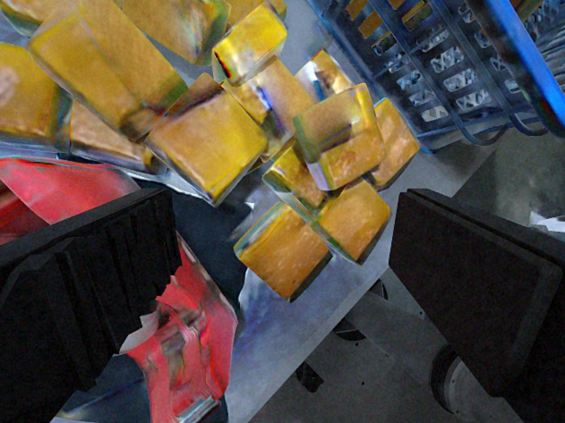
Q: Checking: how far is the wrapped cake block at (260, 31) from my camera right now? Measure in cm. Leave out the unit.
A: 20.2
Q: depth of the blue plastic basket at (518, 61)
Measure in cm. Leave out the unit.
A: 18.1
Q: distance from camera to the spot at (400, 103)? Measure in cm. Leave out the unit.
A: 29.8
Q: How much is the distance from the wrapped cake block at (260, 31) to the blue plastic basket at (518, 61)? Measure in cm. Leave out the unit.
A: 20.2
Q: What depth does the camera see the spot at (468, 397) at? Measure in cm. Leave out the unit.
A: 42.9
